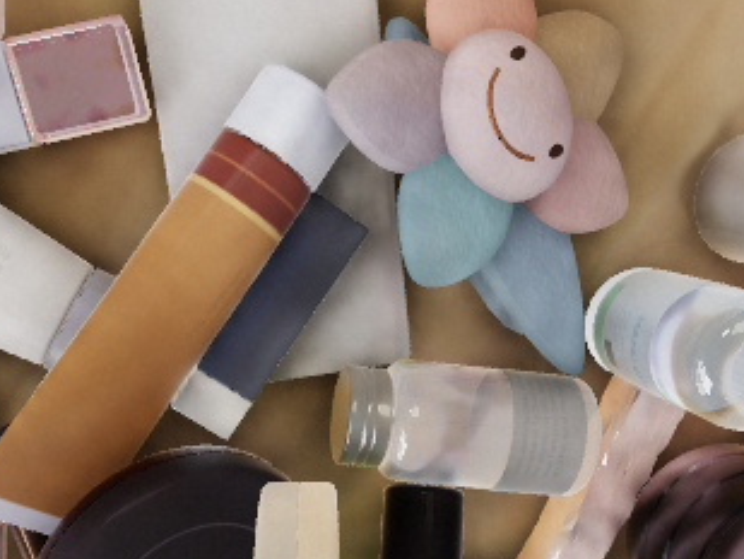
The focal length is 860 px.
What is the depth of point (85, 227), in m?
0.27
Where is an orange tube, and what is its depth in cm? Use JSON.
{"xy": [225, 244], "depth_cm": 23.1}
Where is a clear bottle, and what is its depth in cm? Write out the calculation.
Position in the image: (487, 422)
Edges: (392, 419), (601, 439)
Apparent span = √((601 − 392)² + (439 − 419)²) = 210 px
True span ≈ 6.6 cm
Depth = focal length × true span / apparent span = 860 × 6.6 / 210 = 27.0 cm
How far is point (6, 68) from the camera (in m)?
0.23
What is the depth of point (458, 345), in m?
0.29
